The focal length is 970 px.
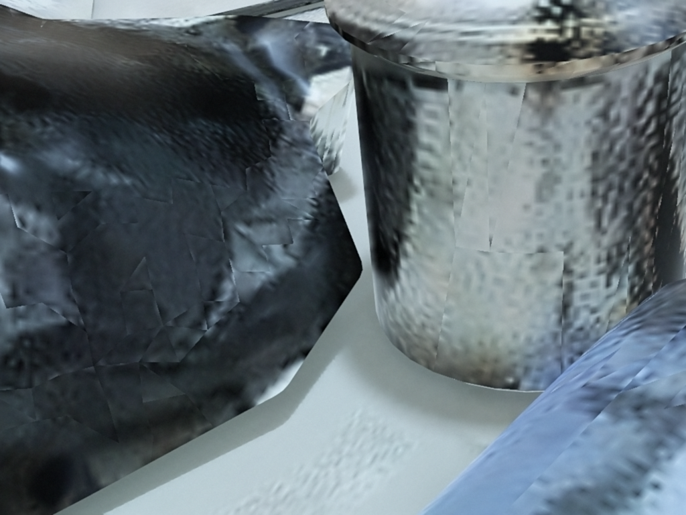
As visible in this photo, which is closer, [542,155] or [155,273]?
[542,155]

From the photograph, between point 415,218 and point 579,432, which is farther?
point 415,218

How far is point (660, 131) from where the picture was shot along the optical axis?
20.3cm

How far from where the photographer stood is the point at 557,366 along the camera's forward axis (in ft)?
0.754

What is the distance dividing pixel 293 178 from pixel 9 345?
96mm

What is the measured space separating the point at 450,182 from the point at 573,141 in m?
0.027

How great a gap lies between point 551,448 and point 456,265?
3.07 inches

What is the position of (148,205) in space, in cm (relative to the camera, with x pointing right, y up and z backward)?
(-4.7, 1.2, -23.3)

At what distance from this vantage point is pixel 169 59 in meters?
0.290

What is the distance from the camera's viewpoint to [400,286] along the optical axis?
23.9cm

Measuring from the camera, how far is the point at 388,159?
0.723 ft

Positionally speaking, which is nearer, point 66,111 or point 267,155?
point 66,111

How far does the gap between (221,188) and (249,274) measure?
0.024 meters

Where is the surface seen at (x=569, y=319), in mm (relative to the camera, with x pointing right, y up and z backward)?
(52, -14, -222)

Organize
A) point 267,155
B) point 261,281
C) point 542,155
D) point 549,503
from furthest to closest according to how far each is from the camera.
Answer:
point 267,155 > point 261,281 > point 542,155 > point 549,503

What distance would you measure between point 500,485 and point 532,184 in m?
0.077

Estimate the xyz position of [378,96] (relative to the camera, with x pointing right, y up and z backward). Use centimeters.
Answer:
(0.8, 3.5, -21.3)

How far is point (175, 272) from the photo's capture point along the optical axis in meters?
0.234

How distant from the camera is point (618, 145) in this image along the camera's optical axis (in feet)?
0.653

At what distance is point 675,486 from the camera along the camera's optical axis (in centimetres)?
13.8

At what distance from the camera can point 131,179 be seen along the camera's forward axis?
0.767ft

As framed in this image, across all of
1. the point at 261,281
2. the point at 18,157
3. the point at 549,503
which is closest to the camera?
the point at 549,503

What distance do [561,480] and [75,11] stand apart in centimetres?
44.2
